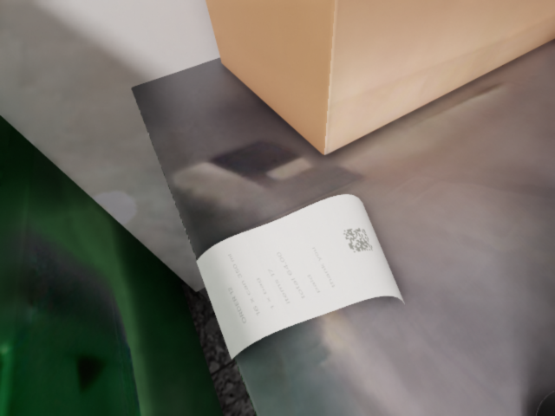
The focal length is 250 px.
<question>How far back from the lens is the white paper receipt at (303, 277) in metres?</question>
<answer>0.151</answer>
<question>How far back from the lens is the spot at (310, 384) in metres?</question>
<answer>0.140</answer>
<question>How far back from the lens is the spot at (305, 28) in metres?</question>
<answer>0.178</answer>
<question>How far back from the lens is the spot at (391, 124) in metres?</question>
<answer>0.263</answer>
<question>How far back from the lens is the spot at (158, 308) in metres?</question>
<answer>0.701</answer>
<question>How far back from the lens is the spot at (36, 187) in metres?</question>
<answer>0.449</answer>
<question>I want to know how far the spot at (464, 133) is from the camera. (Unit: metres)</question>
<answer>0.244</answer>
